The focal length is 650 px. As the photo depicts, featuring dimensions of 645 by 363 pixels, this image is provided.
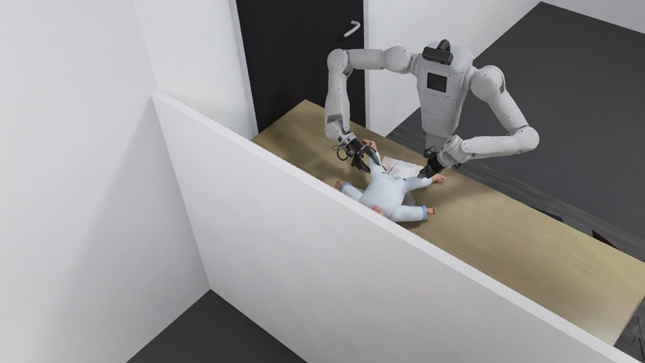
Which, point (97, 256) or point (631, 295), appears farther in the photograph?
point (97, 256)

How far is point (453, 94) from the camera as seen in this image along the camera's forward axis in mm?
2768

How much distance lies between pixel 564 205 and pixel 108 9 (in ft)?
9.034

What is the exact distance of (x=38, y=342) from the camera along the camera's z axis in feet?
8.957

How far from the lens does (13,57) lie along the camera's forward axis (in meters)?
2.103

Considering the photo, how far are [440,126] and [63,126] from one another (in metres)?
1.585

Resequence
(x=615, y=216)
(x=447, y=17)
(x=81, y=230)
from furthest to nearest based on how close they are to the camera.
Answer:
1. (x=447, y=17)
2. (x=615, y=216)
3. (x=81, y=230)

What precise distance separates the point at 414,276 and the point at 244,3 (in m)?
1.432

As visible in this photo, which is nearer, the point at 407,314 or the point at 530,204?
the point at 407,314

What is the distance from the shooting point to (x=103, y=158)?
257.1cm

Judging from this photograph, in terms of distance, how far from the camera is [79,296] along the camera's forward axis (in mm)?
2800

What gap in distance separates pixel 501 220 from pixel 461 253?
0.253m

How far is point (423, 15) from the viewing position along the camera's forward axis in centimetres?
403.1

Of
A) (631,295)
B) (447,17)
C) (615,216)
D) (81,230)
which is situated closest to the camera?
(631,295)

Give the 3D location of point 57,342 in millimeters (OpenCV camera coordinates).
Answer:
(-1151, 697, 2816)

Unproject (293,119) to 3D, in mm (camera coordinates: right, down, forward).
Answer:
(-150, -318, 3329)

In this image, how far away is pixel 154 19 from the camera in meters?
2.468

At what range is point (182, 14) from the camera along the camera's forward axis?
2562 millimetres

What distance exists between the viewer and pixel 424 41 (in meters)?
4.182

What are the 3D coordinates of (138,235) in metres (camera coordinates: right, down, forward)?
(-0.825, 0.242, 2.919)

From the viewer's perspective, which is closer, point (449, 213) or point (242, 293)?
point (449, 213)

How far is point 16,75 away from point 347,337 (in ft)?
5.225

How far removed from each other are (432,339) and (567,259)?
738 mm
